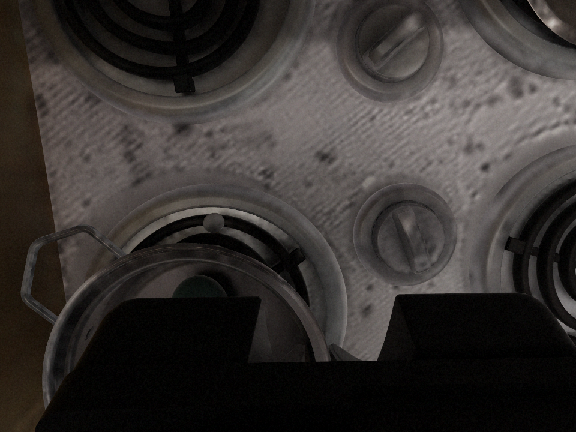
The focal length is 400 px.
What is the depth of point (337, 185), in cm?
20.8
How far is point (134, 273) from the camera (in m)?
0.142
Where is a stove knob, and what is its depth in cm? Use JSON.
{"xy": [419, 244], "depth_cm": 19.0}
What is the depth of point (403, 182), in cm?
20.9
